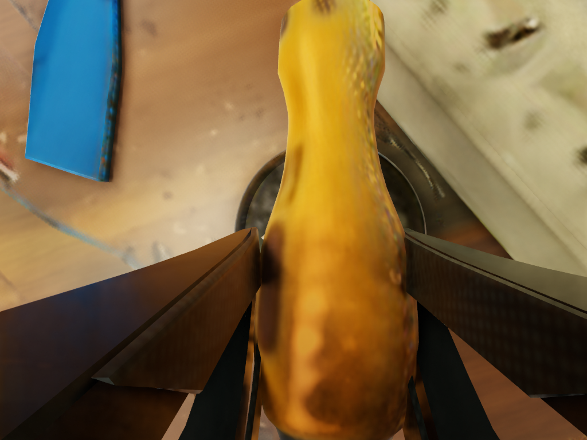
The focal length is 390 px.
- fingertip plane to the blue strip at (84,33): 9.4 cm
- fingers-to-blue strip at (84,33) vertical offset, tool frame: Up: 4.0 cm
- the blue strip at (84,33) left/right from fingers: Left: 8.5 cm
